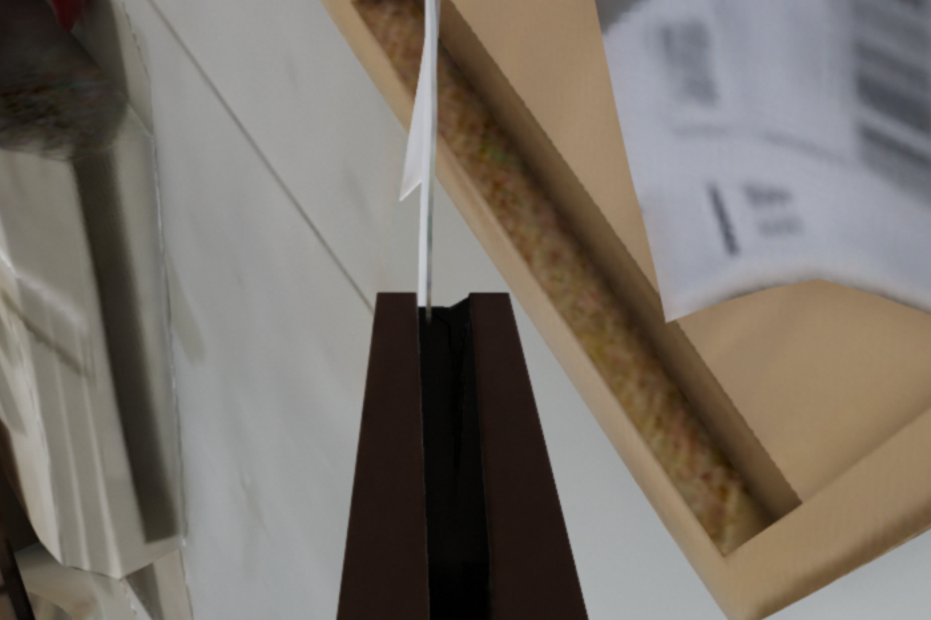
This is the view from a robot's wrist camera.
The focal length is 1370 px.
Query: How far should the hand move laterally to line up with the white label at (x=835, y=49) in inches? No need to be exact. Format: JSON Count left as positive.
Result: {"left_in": -2}
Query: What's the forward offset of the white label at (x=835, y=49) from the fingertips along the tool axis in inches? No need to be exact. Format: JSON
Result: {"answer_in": 2}
